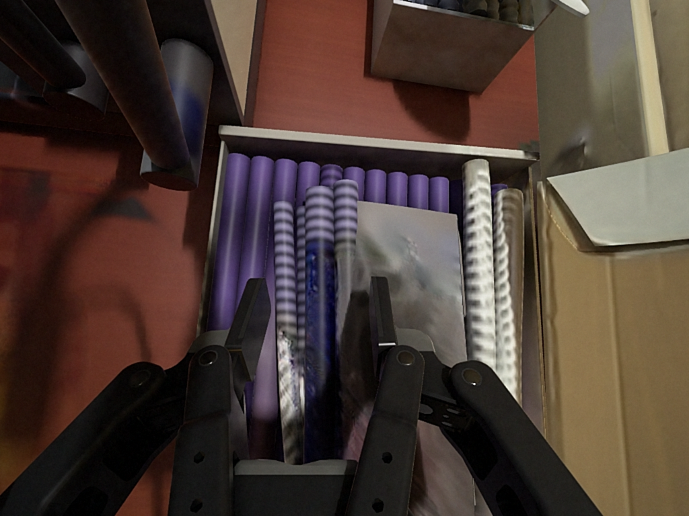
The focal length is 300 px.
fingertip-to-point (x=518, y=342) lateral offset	11 centimetres to the right
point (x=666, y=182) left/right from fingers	17 centimetres to the right
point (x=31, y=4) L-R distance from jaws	10 centimetres to the left
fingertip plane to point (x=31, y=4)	4 centimetres
